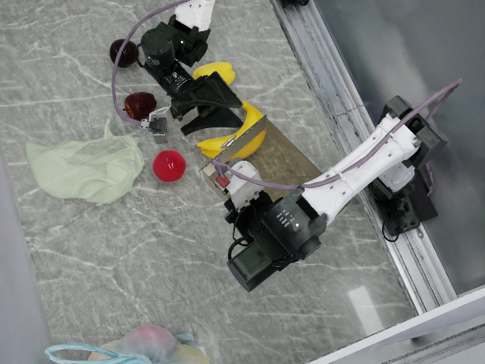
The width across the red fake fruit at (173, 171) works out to 0.07 m.
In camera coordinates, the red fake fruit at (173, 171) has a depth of 1.27 m.
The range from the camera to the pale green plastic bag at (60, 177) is 1.19 m.
